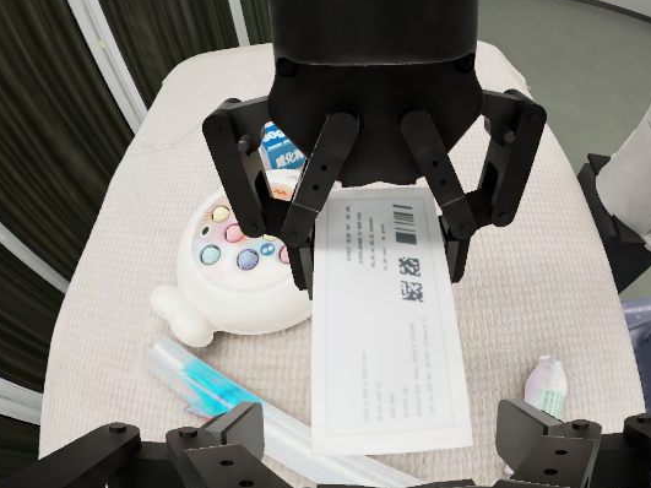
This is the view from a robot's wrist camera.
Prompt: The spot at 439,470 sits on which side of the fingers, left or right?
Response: I'm going with right.

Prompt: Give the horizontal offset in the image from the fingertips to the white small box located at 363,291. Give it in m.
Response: Probably 0.007 metres to the left.

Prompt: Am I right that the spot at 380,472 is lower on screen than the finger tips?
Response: Yes.

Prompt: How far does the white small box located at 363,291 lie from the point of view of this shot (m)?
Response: Roughly 0.159 metres from the viewpoint.

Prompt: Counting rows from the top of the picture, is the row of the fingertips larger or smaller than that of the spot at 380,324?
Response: The row number is larger for the fingertips.

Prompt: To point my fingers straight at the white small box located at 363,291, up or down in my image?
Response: Up, in the camera frame.

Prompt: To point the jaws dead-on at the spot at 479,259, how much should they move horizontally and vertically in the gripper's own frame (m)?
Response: Adjust 0.129 metres to the right and 0.095 metres up.

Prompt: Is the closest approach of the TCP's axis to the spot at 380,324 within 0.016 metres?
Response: No.

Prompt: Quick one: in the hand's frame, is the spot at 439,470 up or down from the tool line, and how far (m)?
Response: Estimate: 0.115 metres down.

